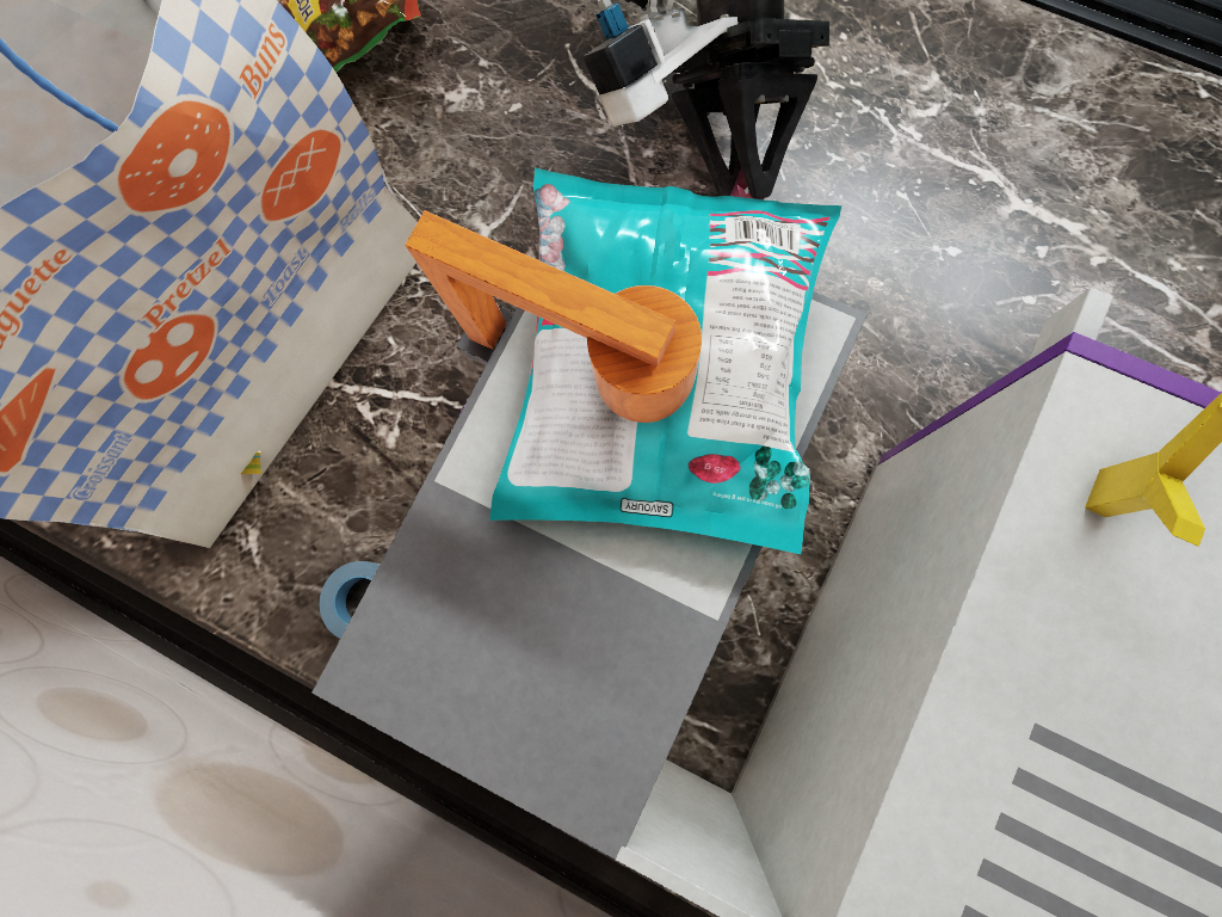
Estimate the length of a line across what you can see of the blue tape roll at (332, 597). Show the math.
Real span ≈ 4.7 cm
Edges: (325, 624), (359, 561)
Span in the image = sqrt((359 - 325)^2 + (624 - 561)^2) = 72 px
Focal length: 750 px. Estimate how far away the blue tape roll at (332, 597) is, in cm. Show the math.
Distance from the camera = focal length * real span / span in the image = 750 * 4.7 / 72 = 49.0 cm
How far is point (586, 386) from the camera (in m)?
0.286
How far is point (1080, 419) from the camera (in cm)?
27.6
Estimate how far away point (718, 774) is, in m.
0.495
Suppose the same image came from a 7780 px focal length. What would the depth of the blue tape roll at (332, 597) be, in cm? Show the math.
Distance from the camera = focal length * real span / span in the image = 7780 * 4.7 / 72 = 507.9 cm
